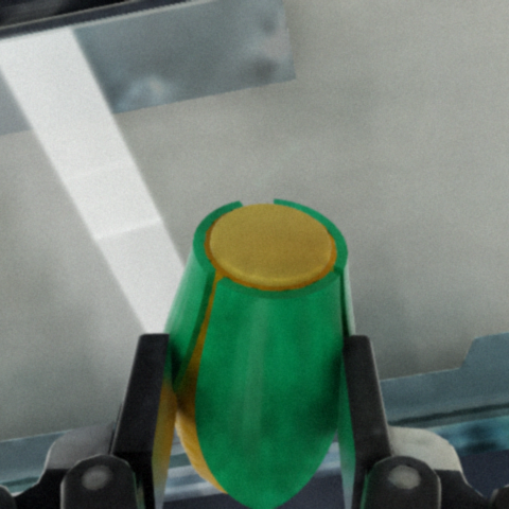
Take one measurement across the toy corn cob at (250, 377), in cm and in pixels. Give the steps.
True size ≈ 6.5 cm
Endpoints: (228, 494), (284, 200)
Size in the image = √((284 − 228)² + (494 − 200)²) = 299 px
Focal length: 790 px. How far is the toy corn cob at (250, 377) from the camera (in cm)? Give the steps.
Depth = focal length × true size / size in the image = 790 × 6.5 / 299 = 17.2 cm
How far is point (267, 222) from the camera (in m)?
0.160
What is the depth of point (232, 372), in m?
0.155
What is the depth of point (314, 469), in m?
0.176
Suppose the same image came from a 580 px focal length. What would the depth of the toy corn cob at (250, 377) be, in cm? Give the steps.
Depth = focal length × true size / size in the image = 580 × 6.5 / 299 = 12.6 cm
